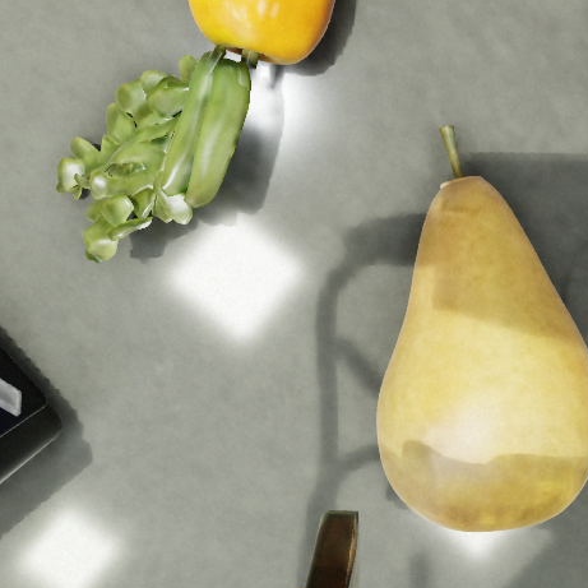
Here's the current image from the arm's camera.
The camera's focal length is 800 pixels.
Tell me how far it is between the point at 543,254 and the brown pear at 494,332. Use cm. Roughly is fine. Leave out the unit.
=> 6
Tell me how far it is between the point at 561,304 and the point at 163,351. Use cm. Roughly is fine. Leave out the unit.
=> 13
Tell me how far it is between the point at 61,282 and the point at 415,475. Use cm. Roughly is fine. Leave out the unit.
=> 14
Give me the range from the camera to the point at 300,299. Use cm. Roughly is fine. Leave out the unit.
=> 27
